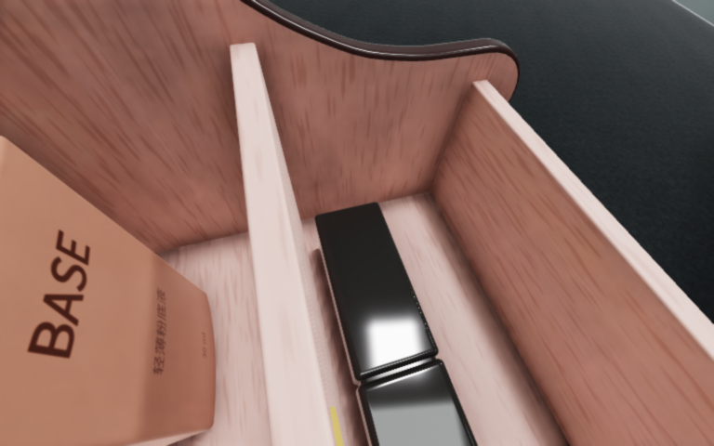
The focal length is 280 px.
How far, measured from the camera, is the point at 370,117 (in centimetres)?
7.4

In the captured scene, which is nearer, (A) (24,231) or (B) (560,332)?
(A) (24,231)

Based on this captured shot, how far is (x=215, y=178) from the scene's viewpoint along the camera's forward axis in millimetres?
76

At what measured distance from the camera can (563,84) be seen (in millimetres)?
238

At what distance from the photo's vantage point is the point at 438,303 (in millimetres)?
87

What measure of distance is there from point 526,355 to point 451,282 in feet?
0.089

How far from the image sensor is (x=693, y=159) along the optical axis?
193 millimetres

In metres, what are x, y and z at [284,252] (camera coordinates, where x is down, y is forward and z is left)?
(0.003, 0.029, 0.007)

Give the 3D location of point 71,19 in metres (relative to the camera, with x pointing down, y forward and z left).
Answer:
(-0.031, 0.043, 0.043)

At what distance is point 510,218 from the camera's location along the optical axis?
0.071 m

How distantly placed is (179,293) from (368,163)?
62 mm

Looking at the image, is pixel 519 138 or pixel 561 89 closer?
pixel 519 138

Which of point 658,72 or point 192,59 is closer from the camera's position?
point 192,59

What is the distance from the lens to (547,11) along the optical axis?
315mm

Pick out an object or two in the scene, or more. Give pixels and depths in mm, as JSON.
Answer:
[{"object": "black lipstick tube", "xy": [427, 410], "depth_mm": 56}]

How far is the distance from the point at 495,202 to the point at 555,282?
0.024 m

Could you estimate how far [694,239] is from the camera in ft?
0.518

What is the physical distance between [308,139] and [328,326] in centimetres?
5.3
